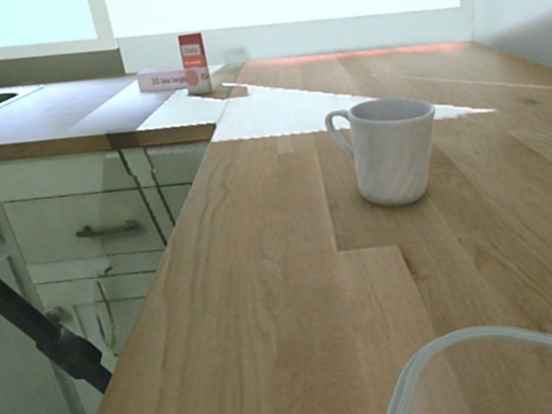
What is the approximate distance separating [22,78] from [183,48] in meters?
0.646

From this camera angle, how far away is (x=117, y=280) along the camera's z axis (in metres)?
0.939

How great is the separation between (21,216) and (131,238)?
188mm

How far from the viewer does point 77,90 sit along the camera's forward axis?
1.185 metres

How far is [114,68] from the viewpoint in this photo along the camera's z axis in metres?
1.349

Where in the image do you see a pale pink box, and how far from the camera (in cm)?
[149,77], 106.1 cm

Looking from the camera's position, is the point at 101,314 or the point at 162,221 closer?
the point at 162,221

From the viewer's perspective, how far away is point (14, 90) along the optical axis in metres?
1.252

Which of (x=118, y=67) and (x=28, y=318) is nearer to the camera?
(x=28, y=318)

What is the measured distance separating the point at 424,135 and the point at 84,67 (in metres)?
1.189

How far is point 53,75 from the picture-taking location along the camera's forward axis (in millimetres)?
1360

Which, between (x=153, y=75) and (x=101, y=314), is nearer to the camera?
(x=101, y=314)

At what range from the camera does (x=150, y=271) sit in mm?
934

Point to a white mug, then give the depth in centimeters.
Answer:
(394,128), 40.4 centimeters

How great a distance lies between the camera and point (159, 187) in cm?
85.2

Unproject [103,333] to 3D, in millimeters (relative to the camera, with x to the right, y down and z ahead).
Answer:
(-342, 253, 1002)

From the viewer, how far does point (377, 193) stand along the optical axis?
17.52 inches

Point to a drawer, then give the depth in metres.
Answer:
(117, 223), 0.884 metres

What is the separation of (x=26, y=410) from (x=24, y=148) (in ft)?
1.985

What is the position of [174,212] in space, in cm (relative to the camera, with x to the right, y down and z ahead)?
(-18.0, 0.8, 87.3)
